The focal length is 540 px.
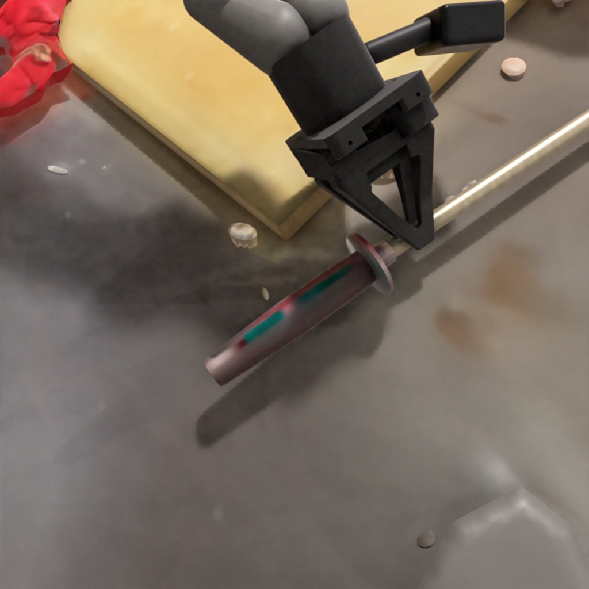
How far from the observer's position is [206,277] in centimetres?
42.2

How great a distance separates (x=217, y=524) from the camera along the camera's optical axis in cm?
34.4

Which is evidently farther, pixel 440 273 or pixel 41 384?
pixel 41 384

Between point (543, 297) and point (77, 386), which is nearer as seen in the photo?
point (543, 297)

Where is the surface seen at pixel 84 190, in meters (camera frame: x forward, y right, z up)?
(0.491, -0.190, 0.095)

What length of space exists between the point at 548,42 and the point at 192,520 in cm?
44.8

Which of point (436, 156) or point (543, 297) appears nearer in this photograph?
point (543, 297)

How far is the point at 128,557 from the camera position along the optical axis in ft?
1.146

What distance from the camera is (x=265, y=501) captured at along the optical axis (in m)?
0.343

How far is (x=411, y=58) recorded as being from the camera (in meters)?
0.431

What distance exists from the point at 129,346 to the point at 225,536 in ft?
0.517

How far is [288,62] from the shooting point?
298mm

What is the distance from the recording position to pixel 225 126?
449 mm

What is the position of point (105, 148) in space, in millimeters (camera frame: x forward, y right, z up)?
(507, -177, 137)

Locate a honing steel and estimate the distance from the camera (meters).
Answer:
[242, 351], 0.340 meters

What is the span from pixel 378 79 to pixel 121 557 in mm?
336

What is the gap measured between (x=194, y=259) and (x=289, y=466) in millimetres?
178

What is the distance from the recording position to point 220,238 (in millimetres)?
433
